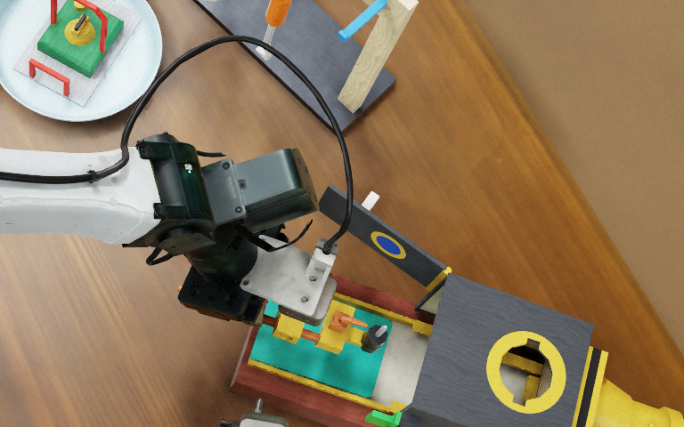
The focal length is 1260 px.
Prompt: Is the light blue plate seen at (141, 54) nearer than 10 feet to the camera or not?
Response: Yes.

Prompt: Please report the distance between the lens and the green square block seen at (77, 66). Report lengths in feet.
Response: 4.4 feet.

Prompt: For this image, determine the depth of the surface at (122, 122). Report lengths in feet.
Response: 4.4 feet.

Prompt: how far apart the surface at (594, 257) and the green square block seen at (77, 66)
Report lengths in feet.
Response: 2.0 feet.

